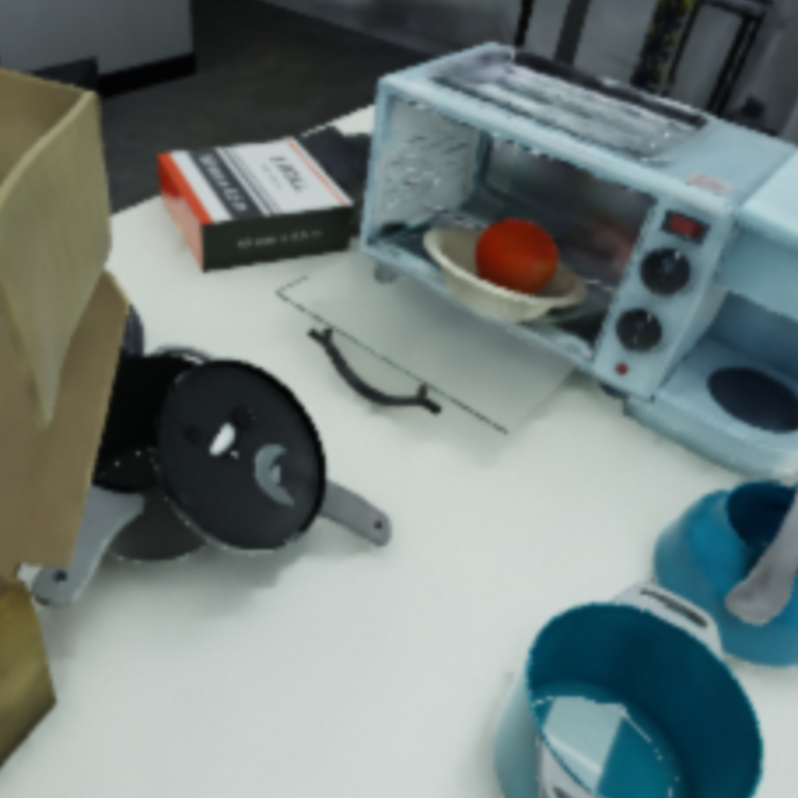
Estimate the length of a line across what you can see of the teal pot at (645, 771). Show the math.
Actual size ≈ 13.4 cm
Edges: (500, 791), (741, 682)
Size in the image = √((741 − 500)² + (791 − 682)²) = 265 px
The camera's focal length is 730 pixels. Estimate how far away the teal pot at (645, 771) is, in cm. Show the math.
Distance from the camera = focal length × actual size ÷ size in the image = 730 × 13.4 ÷ 265 = 36.9 cm
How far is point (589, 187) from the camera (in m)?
0.735
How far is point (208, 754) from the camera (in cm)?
38.8
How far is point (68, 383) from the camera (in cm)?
30.1
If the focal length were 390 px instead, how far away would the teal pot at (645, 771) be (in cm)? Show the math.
Distance from the camera = focal length × actual size ÷ size in the image = 390 × 13.4 ÷ 265 = 19.7 cm
